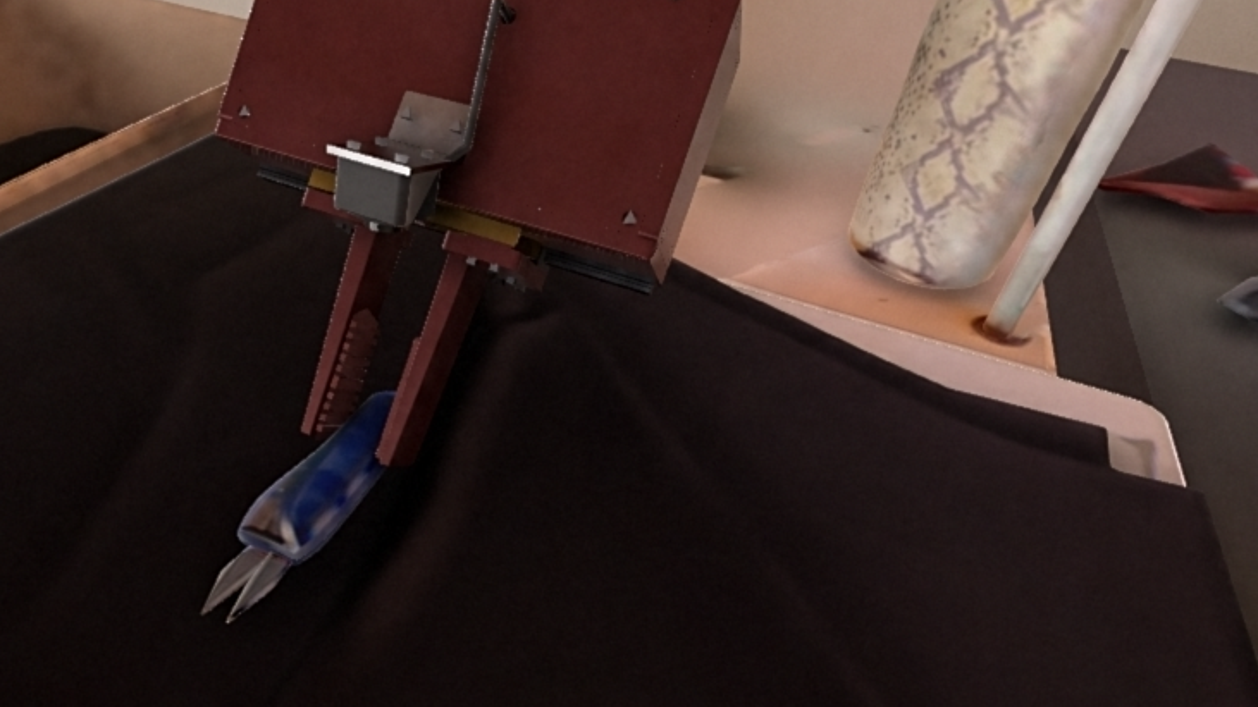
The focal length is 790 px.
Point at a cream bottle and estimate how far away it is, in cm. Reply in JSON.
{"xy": [1033, 28], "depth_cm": 37.1}
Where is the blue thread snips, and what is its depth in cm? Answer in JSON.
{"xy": [303, 497], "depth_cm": 25.5}
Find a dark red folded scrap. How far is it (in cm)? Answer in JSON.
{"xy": [1190, 179], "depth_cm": 65.0}
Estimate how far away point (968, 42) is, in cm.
39.0
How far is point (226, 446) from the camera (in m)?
0.306
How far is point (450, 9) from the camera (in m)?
0.256
